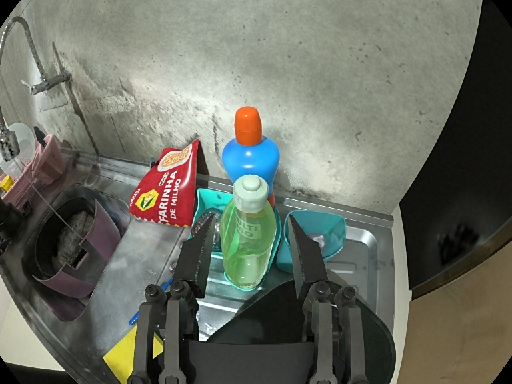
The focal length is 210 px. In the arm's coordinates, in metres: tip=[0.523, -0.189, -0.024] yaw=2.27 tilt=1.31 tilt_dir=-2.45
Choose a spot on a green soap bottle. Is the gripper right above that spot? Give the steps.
Green soap bottle: at (244, 236)
Where the gripper would land: (252, 250)
Gap right in the picture ~ -0.007 m
Gap up in the picture ~ 0.004 m
Picture right, in the arm's axes = (cos(yaw), sin(yaw)) = (cos(2.27), sin(2.27)) = (-0.644, 0.765)
Picture up, in the arm's axes = (-sin(yaw), cos(yaw)) = (-0.765, -0.644)
Move = gap right * picture right + gap up * picture up = -0.007 * (-0.644, 0.765) + 0.004 * (-0.765, -0.644) = (0.001, -0.008) m
Target = tip + move = (0.523, -0.189) + (0.001, -0.008) = (0.524, -0.197) m
Distance to move = sqrt(0.001**2 + (-0.008)**2) = 0.008 m
Lined up (within 0.02 m)? 0.008 < 0.02, so yes
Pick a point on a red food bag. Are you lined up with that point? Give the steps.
Red food bag: at (155, 199)
Where the gripper would land: (252, 250)
Gap right in the picture ~ -0.203 m
Gap up in the picture ~ 0.163 m
Picture right, in the arm's axes = (cos(yaw), sin(yaw)) = (cos(2.27), sin(2.27)) = (-0.644, 0.765)
Picture up, in the arm's axes = (-sin(yaw), cos(yaw)) = (-0.765, -0.644)
Move = gap right * picture right + gap up * picture up = -0.203 * (-0.644, 0.765) + 0.163 * (-0.765, -0.644) = (0.006, -0.260) m
Target = tip + move = (0.523, -0.189) + (0.006, -0.260) = (0.529, -0.449) m
Distance to move = sqrt(0.006**2 + (-0.260)**2) = 0.260 m
Lined up (within 0.02 m)? 0.260 >= 0.02, so no
